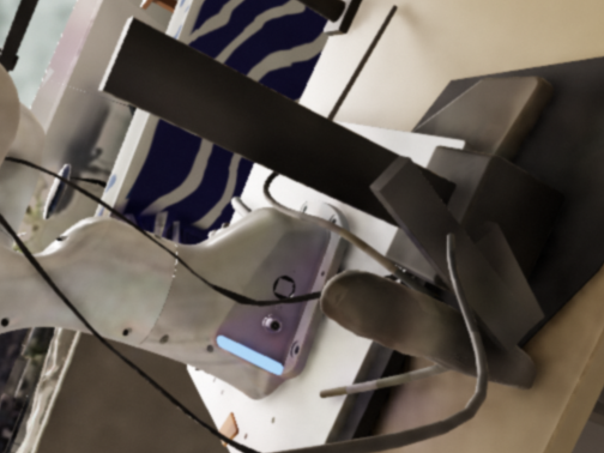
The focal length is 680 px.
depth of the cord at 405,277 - 50.8 cm
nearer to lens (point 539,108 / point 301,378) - point 539,108
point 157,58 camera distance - 39.4 cm
